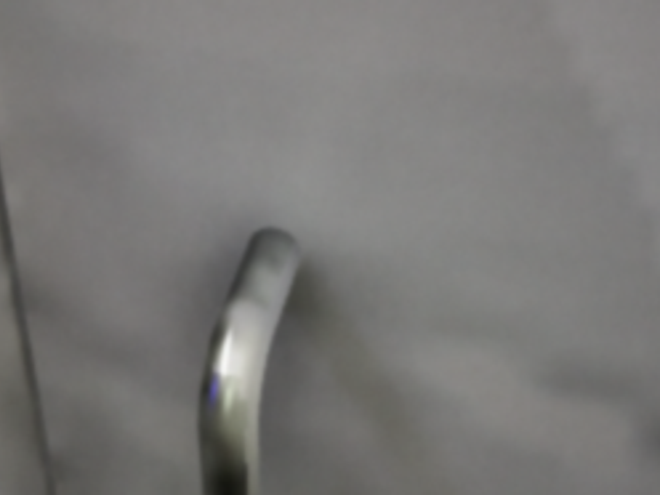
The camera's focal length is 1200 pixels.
### camera to the point at <469, 299> distance pls
In inches, please.
Its depth is about 6.4 inches.

### How far into the scene is the point at <51, 232>, counting from the camera, in inches?
I'd say 6.7 inches.

### How far into the scene is the point at <57, 341>, counting from the camera, in inches?
About 7.2 inches.

### I need the actual distance from the point at <405, 355> to the point at <504, 419>, not the on-screen one. In inches, please.
My estimate is 0.7 inches.

### So how far is the point at <469, 299> from the point at <51, 232>, in inches?
Estimated: 2.4 inches.

